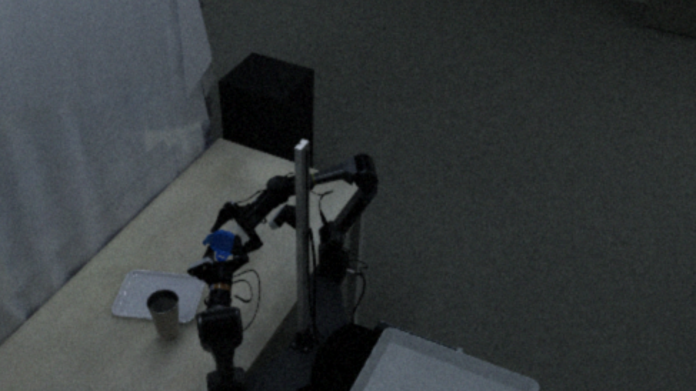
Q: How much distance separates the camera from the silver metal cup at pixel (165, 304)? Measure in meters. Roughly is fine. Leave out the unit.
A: 2.1
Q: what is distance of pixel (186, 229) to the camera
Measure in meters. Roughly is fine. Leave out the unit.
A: 2.5
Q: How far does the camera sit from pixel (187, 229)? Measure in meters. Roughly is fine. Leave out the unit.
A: 2.5
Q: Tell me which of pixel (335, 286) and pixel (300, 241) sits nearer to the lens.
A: pixel (300, 241)
